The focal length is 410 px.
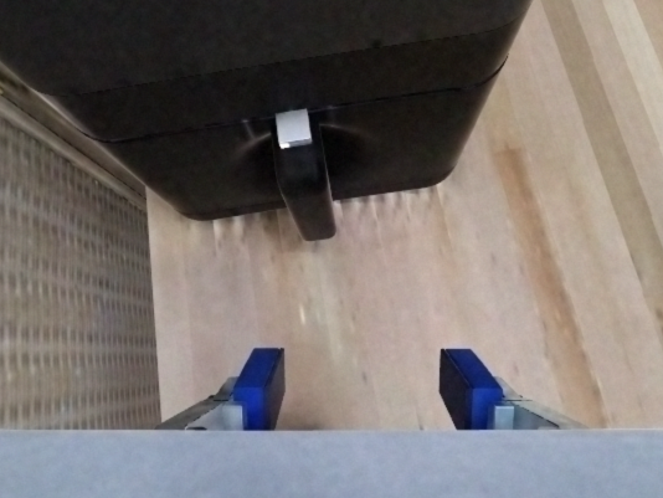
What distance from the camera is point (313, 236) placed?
0.349m

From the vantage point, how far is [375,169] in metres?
0.349

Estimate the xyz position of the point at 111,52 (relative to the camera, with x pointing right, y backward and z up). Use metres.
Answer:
(-0.104, -0.196, 0.093)

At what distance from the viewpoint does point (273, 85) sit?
232 millimetres

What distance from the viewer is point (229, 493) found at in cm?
7.2

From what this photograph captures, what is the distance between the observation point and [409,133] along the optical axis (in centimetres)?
29.8

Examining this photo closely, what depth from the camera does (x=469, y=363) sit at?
142mm

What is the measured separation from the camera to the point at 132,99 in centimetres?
22.8

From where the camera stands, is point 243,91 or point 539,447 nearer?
point 539,447

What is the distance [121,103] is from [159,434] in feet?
0.658

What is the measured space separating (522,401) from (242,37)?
0.637ft

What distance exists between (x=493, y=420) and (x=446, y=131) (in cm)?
23.0

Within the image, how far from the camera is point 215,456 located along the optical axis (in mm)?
82

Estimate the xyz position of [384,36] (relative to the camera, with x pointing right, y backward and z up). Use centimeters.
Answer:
(2.7, -20.7, 10.8)

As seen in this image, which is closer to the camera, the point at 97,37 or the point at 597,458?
the point at 597,458

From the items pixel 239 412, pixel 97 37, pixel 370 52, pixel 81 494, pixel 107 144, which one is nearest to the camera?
pixel 81 494

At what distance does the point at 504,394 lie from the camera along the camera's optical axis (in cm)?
12.6

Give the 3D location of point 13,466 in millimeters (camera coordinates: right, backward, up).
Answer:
(-61, -80, -42)

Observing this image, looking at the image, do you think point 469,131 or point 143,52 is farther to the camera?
point 469,131

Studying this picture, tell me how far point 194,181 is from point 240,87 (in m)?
0.118

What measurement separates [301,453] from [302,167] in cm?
20.0

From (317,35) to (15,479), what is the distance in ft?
0.658

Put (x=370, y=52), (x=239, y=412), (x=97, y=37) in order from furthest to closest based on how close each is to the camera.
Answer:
1. (x=370, y=52)
2. (x=97, y=37)
3. (x=239, y=412)
